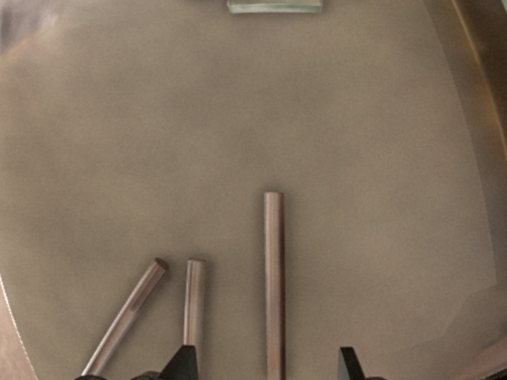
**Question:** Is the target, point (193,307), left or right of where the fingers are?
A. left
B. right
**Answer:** A. left

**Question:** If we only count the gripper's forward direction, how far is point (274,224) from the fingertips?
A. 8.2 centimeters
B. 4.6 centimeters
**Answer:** B. 4.6 centimeters

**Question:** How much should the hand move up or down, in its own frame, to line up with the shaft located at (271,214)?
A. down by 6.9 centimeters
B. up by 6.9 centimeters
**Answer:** B. up by 6.9 centimeters

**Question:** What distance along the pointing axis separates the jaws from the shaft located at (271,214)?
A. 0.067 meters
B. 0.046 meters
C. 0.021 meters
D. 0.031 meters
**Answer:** B. 0.046 meters

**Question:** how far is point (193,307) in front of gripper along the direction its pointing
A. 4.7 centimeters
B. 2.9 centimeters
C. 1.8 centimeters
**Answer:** A. 4.7 centimeters

